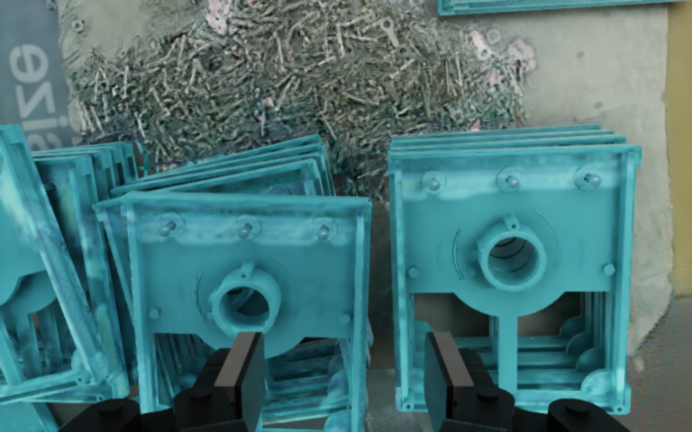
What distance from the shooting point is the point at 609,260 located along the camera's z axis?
26.1 centimetres

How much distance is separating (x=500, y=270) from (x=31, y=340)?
0.721 feet

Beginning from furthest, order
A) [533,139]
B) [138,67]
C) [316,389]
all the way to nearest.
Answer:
[138,67] → [316,389] → [533,139]

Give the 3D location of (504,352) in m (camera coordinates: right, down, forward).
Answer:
(0.068, 0.059, 0.275)

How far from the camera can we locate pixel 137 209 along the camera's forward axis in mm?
251

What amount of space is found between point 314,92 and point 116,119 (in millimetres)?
108

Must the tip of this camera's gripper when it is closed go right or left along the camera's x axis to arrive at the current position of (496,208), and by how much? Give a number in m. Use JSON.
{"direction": "right", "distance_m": 0.063}

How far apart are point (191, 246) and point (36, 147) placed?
14.0 centimetres

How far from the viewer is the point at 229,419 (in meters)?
0.13

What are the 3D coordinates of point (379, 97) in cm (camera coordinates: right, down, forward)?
(1.6, -5.7, 30.5)

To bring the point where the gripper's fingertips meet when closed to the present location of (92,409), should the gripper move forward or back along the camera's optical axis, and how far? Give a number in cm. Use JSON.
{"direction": "back", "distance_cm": 4.7}

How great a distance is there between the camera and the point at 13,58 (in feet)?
1.09

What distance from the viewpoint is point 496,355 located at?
0.31m

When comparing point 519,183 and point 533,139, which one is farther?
point 533,139

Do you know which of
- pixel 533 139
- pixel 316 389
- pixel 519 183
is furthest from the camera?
pixel 316 389

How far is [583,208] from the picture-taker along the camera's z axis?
25.8 cm

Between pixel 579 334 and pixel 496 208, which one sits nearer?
pixel 496 208

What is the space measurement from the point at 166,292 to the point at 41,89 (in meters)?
0.15

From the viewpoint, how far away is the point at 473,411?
0.14 metres

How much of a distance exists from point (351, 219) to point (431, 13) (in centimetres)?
11.6

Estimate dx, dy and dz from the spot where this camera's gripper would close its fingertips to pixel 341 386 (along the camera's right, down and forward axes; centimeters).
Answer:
(-0.1, 3.3, 10.2)

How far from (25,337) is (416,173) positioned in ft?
0.66

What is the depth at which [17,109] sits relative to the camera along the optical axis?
0.34 metres

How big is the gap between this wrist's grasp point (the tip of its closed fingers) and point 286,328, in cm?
8.7

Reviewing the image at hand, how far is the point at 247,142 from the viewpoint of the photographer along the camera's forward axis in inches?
12.79

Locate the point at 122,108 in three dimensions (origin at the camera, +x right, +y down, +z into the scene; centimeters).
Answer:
(-11.6, -5.6, 32.8)

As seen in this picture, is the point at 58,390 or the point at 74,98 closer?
the point at 58,390
